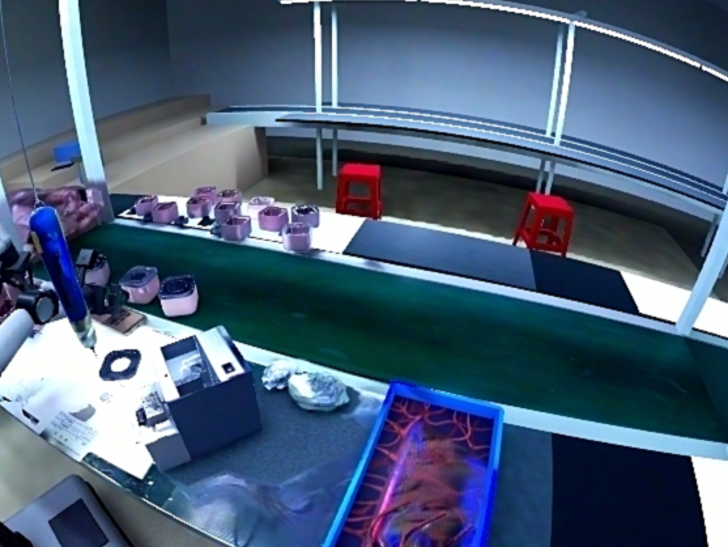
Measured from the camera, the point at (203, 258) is 112.7 centimeters away.
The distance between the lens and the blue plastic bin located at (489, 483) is 50.1 centimeters.
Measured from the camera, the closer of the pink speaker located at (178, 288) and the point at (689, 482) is the point at (689, 482).
